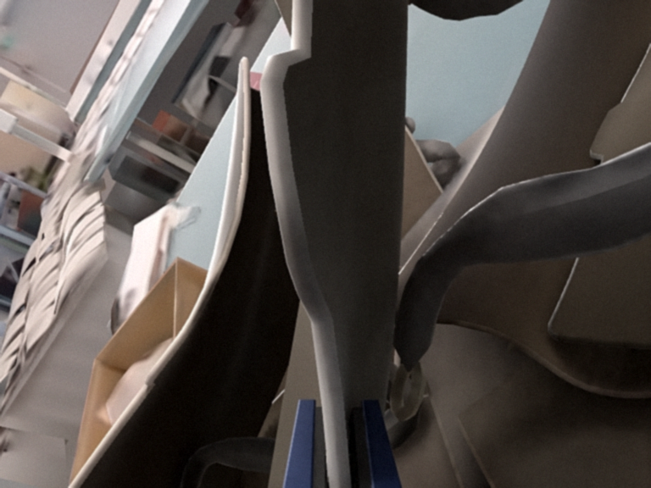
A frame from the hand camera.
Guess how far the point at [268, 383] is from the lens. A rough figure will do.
39 centimeters

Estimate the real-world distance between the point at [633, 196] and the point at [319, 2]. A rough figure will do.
7 centimeters

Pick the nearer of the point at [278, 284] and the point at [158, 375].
the point at [158, 375]

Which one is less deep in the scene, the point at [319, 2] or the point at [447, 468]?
the point at [319, 2]

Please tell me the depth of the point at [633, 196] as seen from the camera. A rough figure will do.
11 centimeters

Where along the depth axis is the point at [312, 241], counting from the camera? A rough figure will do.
9 centimeters

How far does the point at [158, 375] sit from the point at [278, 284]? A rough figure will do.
14 centimeters

